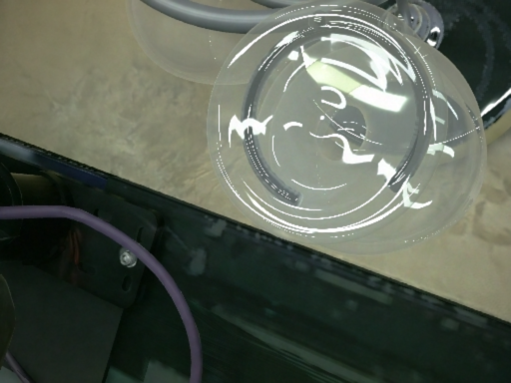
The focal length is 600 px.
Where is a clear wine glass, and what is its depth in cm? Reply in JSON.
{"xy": [298, 136], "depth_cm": 13.9}
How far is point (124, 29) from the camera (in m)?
0.44
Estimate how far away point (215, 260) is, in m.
0.40
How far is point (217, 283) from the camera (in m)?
0.40
